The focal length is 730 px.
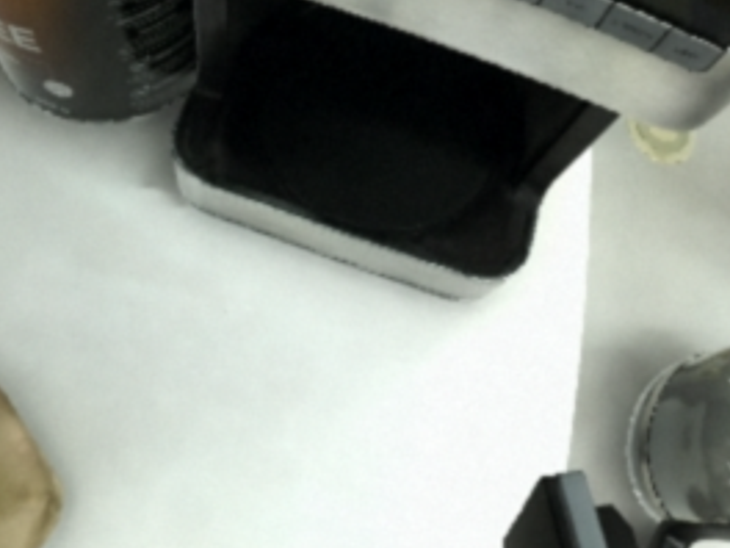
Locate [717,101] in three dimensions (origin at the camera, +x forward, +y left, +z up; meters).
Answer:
(0.187, -0.102, 0.046)

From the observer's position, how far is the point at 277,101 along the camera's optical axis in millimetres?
386

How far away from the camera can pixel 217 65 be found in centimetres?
36.4

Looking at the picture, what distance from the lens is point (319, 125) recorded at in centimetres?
38.6

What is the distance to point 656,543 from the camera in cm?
50.8

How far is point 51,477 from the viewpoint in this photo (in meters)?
0.346

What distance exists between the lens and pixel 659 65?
0.584ft

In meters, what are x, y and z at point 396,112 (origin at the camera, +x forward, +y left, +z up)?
(0.396, -0.019, 0.089)

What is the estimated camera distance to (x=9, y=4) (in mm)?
292

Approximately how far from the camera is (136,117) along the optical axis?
415 millimetres

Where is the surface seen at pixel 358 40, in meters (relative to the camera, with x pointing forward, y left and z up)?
(0.404, 0.002, 0.134)

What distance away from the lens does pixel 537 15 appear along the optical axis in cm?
17.5
